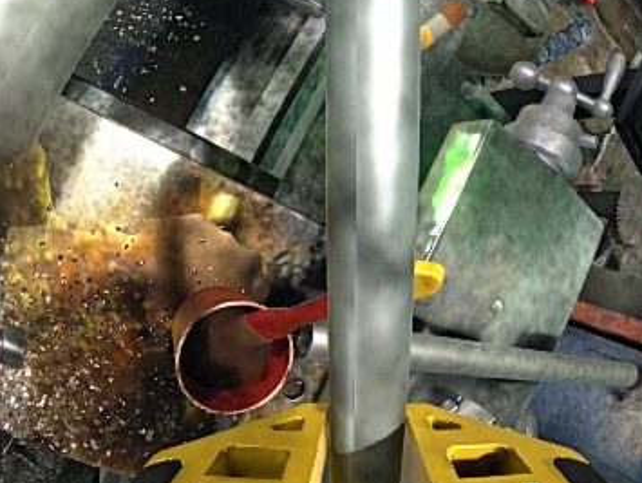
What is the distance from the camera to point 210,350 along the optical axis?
250mm

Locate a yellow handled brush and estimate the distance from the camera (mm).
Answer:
[436,22], 356 mm

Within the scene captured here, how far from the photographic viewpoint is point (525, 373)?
27.0cm

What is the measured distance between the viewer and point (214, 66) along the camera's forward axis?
0.843 metres

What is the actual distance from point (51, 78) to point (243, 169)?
0.696 ft

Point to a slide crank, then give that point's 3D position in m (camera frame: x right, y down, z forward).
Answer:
(547, 140), at (0.146, -0.069, 0.279)

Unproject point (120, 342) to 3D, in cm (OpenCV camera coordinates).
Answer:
(-12.2, 5.9, 26.2)

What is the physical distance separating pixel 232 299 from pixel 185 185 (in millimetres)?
80

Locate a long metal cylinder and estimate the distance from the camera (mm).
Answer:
(360, 46), 61 mm

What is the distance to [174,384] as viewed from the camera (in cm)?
27.8

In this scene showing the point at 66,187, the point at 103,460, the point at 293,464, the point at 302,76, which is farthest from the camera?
the point at 302,76

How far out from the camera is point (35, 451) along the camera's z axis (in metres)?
0.375

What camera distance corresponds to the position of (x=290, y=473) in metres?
0.060

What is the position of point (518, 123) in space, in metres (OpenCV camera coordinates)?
(0.132, -0.083, 0.294)

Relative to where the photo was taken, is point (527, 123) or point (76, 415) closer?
point (76, 415)

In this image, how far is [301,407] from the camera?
8.5 cm

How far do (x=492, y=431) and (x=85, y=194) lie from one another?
0.822 ft

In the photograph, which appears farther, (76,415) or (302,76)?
(302,76)

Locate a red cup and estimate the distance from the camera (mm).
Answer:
(216, 386), 253 mm

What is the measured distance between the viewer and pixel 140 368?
10.62 inches

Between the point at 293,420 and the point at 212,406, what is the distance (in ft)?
0.549
